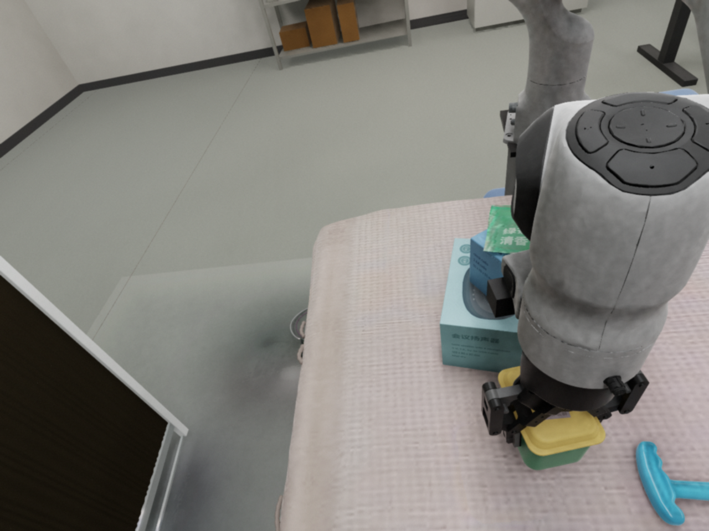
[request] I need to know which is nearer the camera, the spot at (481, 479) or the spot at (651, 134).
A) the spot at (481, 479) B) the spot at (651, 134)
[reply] B)
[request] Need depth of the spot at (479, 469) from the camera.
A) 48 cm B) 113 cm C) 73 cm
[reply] A)
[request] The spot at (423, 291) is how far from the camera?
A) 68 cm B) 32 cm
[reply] A)
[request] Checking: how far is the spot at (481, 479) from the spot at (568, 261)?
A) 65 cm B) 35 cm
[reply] B)
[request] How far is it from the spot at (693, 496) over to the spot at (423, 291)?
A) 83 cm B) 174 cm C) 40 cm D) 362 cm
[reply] C)
